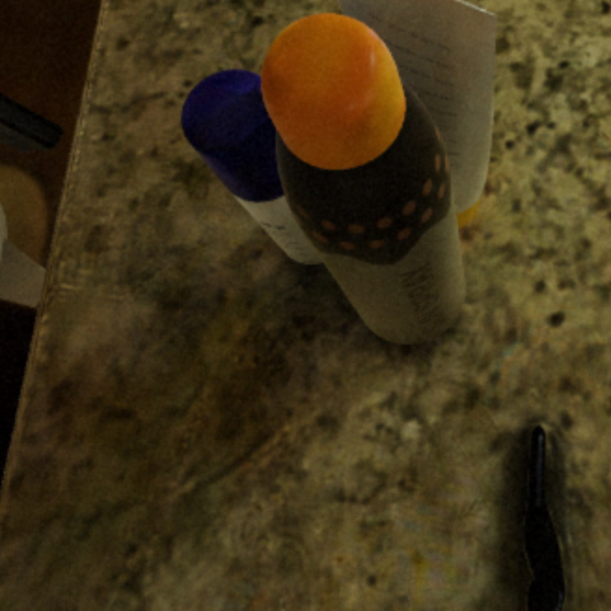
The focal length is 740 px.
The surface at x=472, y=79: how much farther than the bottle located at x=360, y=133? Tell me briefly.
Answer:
Depth difference is 55mm.
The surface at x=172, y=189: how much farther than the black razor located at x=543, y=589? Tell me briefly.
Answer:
Depth difference is 101mm.
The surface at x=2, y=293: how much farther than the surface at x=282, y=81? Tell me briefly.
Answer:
Depth difference is 1228mm.
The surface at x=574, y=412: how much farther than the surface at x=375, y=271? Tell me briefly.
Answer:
Depth difference is 80mm.
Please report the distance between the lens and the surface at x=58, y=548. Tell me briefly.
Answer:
About 364mm from the camera.
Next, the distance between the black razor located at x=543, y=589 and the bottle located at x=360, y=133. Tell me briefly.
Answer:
Roughly 214mm.
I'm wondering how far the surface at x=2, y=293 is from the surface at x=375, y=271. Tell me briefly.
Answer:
My estimate is 1273mm.
